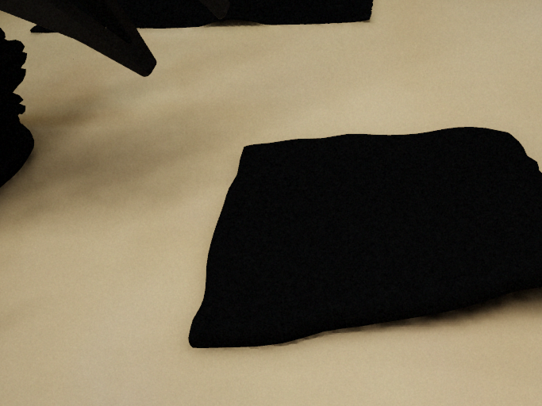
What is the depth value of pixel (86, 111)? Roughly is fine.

46 centimetres

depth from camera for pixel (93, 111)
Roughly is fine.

46 centimetres

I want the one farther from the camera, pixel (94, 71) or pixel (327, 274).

Pixel (94, 71)

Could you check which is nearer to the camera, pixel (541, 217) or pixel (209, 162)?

Pixel (541, 217)

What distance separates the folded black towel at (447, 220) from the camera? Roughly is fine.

29 centimetres

